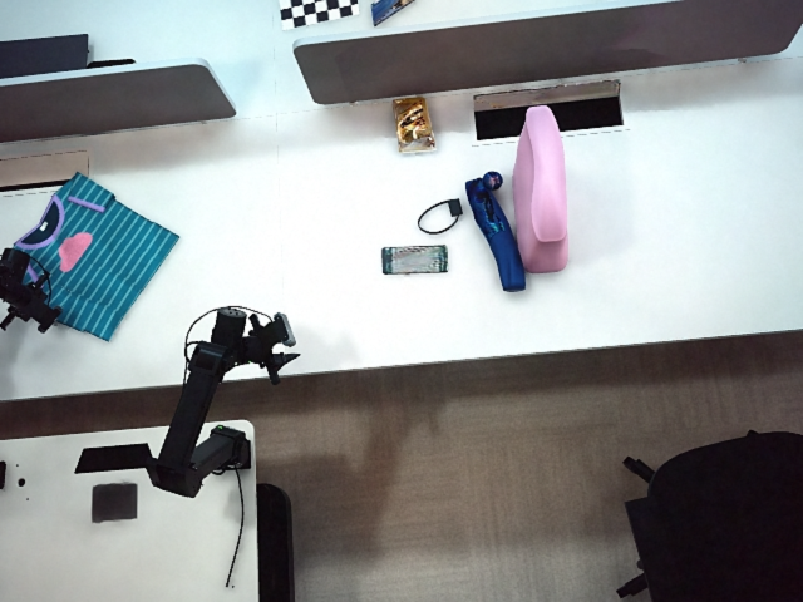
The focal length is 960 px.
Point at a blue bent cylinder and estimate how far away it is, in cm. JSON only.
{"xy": [503, 247], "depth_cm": 231.0}
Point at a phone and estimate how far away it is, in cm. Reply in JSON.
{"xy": [439, 257], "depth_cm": 236.7}
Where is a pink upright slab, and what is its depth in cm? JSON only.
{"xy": [538, 146], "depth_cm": 214.1}
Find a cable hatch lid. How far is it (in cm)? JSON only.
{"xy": [54, 169], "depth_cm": 254.3}
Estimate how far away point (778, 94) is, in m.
2.409
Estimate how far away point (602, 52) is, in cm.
233.2
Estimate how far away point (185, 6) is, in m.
2.643
